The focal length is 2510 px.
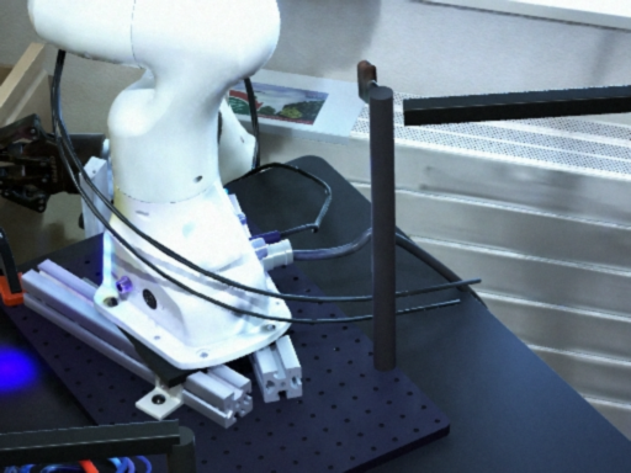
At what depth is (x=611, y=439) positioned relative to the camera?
2.541 m

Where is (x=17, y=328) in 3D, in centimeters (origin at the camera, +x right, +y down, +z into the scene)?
(-31.9, 9.8, 269.3)

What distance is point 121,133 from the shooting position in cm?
251.3

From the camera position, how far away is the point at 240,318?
101.22 inches

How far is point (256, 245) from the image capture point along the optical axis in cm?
261.7

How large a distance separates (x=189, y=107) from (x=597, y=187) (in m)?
0.821

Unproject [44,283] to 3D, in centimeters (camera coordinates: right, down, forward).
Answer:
(-28.9, 5.1, 267.9)

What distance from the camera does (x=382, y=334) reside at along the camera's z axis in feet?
8.479

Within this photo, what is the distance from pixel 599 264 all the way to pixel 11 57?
86.4 centimetres

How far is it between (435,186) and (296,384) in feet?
2.237

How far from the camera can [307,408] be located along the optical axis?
8.441 ft

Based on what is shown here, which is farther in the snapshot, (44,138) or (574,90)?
(44,138)

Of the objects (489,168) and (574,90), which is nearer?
(574,90)

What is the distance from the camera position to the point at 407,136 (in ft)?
10.495

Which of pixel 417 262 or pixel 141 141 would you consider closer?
pixel 141 141

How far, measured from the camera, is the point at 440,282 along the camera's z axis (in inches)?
108.29

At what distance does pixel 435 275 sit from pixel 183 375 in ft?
1.161

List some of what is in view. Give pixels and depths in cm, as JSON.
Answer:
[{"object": "cord", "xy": [290, 232], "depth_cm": 268.4}]
